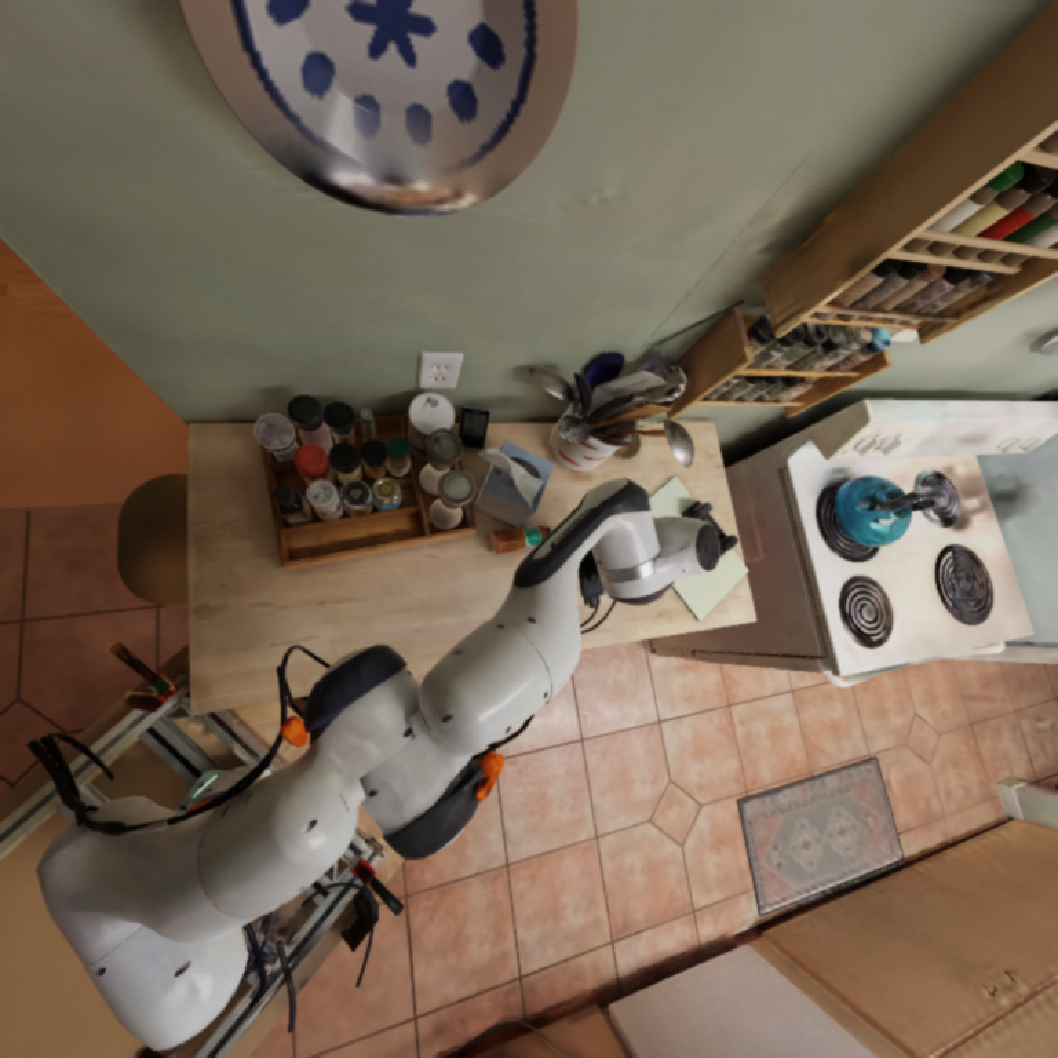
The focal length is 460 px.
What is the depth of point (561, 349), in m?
0.81
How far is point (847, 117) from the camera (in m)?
0.46
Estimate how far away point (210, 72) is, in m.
0.32
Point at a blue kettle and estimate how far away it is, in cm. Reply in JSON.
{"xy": [865, 518], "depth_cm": 118.7}
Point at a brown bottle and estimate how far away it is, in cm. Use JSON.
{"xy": [506, 537], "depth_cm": 95.1}
